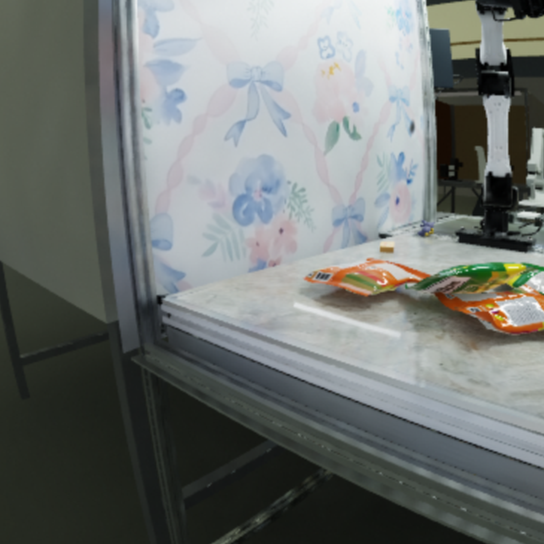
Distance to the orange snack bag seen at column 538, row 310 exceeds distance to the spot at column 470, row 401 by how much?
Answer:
0.125 meters farther.
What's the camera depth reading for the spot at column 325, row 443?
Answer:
Depth: 0.445 meters.
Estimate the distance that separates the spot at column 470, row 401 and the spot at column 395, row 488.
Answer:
About 0.111 meters.
